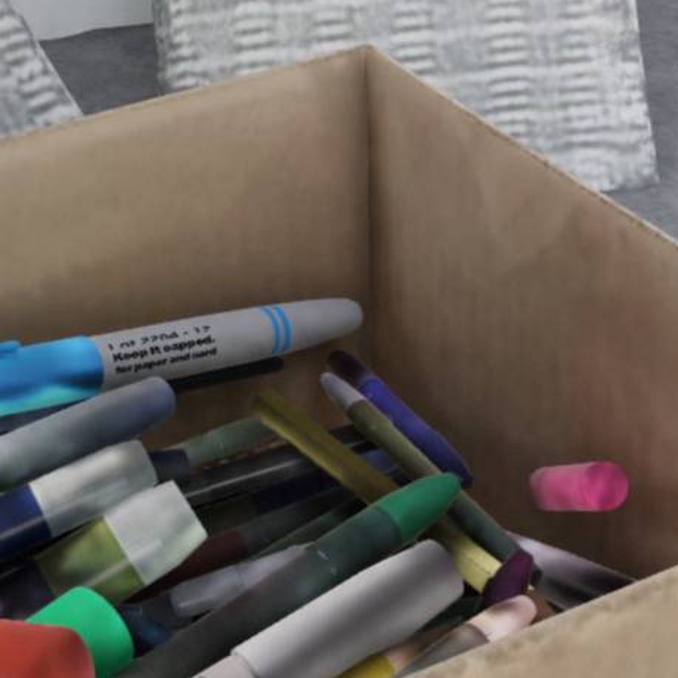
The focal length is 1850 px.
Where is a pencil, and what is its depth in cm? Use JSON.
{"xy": [337, 463], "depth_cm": 40.7}
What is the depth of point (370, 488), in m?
0.40
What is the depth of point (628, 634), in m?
0.27
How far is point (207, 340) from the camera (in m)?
0.43
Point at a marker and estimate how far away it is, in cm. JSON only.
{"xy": [172, 343], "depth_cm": 42.2}
